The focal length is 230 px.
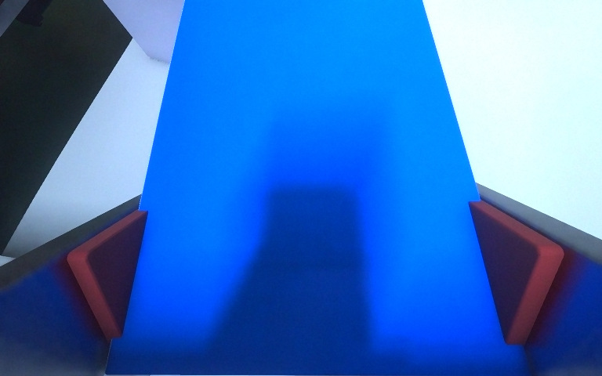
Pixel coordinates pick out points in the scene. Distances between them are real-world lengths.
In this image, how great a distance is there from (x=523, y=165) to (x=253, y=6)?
0.226 meters

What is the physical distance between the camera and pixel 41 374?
0.104 ft

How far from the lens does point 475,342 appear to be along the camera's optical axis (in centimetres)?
3.8

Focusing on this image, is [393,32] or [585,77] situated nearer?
[393,32]

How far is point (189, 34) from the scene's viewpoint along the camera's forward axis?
66 millimetres

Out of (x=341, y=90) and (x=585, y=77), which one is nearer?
(x=341, y=90)

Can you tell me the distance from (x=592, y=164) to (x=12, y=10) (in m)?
0.495

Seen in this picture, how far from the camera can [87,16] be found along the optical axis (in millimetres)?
427

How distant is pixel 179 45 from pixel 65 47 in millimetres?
553

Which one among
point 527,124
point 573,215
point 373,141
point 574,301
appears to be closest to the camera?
point 574,301

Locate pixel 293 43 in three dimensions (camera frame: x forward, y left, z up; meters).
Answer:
(0.063, 0.002, 0.040)

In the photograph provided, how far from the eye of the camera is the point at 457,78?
8.38 inches

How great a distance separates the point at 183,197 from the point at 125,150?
0.702ft

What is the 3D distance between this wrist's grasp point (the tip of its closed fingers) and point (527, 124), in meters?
0.231

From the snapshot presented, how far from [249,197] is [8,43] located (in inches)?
27.32

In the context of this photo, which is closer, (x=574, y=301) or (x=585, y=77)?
(x=574, y=301)

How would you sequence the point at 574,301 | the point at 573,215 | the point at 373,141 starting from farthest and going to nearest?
the point at 573,215 > the point at 373,141 > the point at 574,301

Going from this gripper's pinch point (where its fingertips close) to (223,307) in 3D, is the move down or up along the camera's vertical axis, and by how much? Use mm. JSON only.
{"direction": "down", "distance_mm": 17}

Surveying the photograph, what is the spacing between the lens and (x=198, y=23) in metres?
0.067

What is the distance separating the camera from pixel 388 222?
0.149 ft

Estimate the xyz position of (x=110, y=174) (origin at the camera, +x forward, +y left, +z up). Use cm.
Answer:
(20.3, 16.9, 1.2)

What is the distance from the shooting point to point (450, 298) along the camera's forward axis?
40 millimetres

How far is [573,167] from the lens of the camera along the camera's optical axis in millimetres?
179

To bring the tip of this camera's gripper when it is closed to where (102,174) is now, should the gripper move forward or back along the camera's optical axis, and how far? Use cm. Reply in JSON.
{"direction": "forward", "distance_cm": 12.7}

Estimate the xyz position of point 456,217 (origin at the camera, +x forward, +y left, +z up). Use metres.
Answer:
(0.045, -0.031, -0.006)

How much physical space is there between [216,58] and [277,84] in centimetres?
2.0

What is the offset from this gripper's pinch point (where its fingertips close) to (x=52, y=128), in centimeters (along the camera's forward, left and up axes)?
(27.3, 38.2, 9.7)
